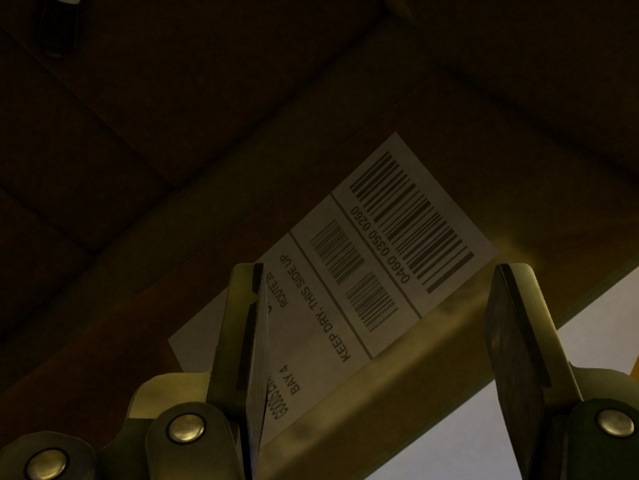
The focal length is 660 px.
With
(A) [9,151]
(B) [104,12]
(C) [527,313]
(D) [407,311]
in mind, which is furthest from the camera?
(A) [9,151]

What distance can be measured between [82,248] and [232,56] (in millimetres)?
163

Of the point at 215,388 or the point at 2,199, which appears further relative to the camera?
the point at 2,199

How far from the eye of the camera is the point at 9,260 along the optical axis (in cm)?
42.3

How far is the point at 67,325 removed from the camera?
1.405 ft

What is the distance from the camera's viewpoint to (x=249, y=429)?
0.104 metres

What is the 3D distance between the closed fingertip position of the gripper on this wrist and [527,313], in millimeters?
33

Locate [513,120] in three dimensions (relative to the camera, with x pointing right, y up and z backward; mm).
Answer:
(91, 56, -309)

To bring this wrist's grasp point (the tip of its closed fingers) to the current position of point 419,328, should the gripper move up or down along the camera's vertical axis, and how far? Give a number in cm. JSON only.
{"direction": "down", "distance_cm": 2.6}

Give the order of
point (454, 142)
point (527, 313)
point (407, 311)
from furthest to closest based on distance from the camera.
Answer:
1. point (454, 142)
2. point (407, 311)
3. point (527, 313)

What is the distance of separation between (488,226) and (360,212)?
7.0cm

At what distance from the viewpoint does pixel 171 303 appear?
368 millimetres

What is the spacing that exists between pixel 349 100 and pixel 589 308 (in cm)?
47.6

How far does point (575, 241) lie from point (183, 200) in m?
0.260

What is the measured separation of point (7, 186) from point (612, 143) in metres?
0.334

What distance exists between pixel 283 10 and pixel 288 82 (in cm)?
4.7

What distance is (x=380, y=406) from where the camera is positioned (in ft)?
0.864

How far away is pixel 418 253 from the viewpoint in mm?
298

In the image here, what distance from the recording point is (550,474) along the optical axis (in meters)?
0.104

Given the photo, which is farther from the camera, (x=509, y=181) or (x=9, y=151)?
(x=9, y=151)

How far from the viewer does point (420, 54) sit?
0.382 metres

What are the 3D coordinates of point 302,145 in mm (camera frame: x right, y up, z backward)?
(-10, 57, -400)

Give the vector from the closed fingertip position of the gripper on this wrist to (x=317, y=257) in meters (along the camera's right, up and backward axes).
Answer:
(-0.013, 0.002, -0.192)

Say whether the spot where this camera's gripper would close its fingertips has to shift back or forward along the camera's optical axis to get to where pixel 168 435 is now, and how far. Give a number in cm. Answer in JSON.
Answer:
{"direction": "back", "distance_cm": 4.6}

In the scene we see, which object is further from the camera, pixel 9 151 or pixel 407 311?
pixel 9 151

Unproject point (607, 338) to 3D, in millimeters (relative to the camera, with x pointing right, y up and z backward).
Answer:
(346, -119, -796)

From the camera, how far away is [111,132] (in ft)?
1.326
